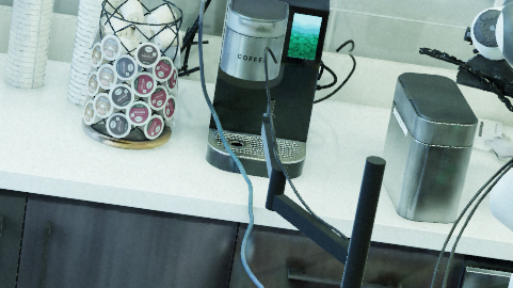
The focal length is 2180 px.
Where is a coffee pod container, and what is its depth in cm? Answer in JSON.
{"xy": [149, 76], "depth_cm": 432.1}
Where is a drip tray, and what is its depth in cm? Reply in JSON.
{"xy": [219, 163], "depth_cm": 435.7}
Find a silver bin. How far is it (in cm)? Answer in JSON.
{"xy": [417, 149], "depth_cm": 420.9}
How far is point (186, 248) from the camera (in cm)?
428.8
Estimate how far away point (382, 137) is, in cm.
462.8
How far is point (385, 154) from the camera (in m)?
4.41
